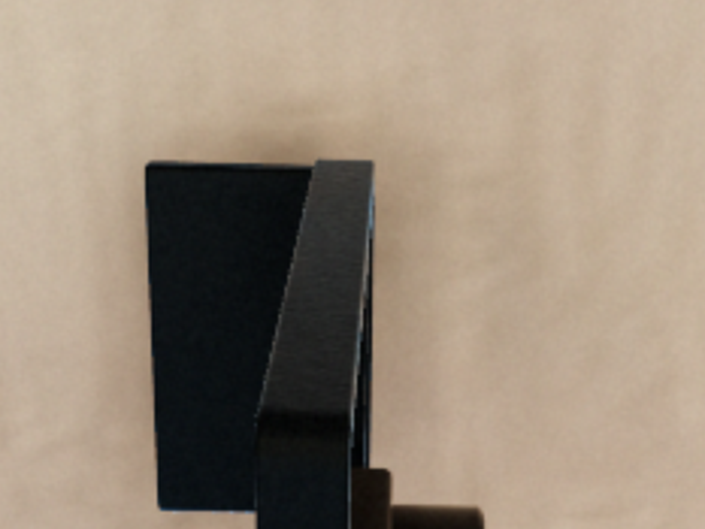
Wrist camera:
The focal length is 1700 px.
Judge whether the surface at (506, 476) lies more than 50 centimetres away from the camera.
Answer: No
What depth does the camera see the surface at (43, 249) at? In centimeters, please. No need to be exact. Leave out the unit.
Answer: 20
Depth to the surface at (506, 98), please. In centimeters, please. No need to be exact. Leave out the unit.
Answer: 19
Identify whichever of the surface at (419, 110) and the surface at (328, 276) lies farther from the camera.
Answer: surface at (419, 110)
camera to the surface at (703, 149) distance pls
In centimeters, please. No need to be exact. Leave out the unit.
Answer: 19
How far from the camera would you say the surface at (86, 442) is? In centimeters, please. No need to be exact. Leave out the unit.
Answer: 21
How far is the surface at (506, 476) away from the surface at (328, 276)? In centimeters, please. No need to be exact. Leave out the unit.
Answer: 8
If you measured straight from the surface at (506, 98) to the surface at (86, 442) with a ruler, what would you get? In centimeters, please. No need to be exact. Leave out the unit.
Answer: 7
